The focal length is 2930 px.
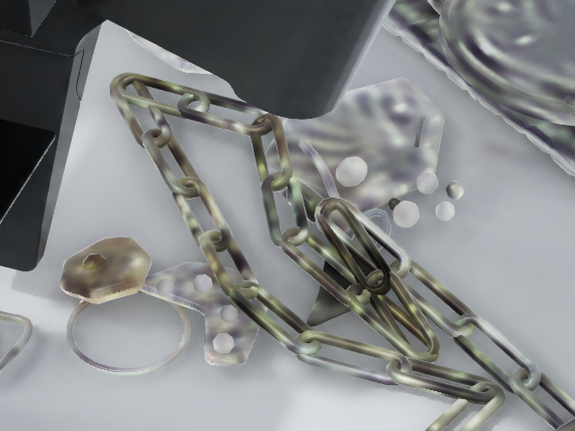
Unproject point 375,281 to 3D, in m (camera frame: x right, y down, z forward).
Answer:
(0.016, 0.012, 0.535)

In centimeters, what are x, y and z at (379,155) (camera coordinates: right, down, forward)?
(1.8, -1.2, 56.6)

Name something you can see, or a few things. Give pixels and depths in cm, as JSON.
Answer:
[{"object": "pearl earring", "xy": [354, 171], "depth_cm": 55.4}, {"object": "gold earring", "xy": [105, 266], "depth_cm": 53.8}, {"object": "thin ring", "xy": [79, 311], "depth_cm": 53.7}, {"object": "bronze chain necklace", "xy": [367, 289], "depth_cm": 53.4}]

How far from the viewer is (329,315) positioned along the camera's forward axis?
535mm

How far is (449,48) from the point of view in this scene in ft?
1.873

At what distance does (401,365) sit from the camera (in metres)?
0.523

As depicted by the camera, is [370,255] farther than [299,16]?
Yes

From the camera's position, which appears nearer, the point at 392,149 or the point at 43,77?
the point at 43,77

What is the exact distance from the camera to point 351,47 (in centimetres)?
42.5

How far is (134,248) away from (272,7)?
129 millimetres

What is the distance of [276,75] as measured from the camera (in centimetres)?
42.8

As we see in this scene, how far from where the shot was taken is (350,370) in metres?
0.523

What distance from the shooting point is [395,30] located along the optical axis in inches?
23.45

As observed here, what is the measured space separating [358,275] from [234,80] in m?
0.110

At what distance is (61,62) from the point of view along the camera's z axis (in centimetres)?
50.2

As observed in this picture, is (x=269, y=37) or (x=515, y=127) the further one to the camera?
(x=515, y=127)

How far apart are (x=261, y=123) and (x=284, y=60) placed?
0.458 ft
